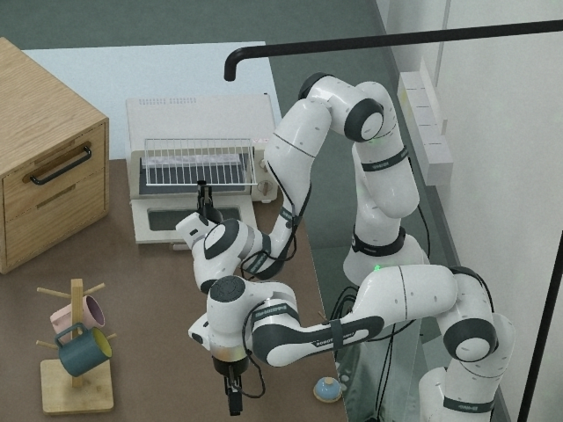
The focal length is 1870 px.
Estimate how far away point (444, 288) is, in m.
3.68
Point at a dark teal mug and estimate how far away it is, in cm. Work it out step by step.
Location: (84, 345)
Endpoints: (59, 359), (103, 334)
Size in the image = sqrt((103 - 59)**2 + (359 - 334)**2) = 51 px
Physical size ~ 11.7 cm
Distance from the camera = focal length * physical size / size in the image = 1870 * 11.7 / 51 = 429.0 cm
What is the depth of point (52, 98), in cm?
452.0
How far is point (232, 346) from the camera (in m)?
3.71
